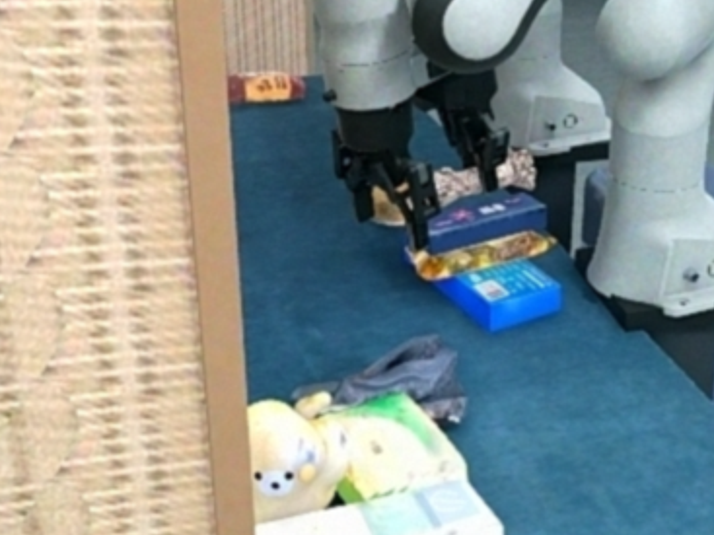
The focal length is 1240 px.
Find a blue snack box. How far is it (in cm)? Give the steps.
Location: (510, 288)
Opposite edges: (459, 306), (556, 283)
Size in pixels = sqrt((556 - 459)**2 + (306 - 283)**2) = 100 px
Physical size ~ 11.8 cm
Depth = focal length * physical size / size in pixels = 1240 * 11.8 / 100 = 146.3 cm
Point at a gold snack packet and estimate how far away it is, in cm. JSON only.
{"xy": [458, 257], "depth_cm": 146.7}
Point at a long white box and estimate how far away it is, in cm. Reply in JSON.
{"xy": [423, 528], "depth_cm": 104.9}
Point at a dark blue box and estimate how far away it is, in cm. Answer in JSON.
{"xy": [512, 209], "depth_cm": 150.1}
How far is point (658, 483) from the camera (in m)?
1.171
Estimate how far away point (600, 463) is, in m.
1.199
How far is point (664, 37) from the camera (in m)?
1.260
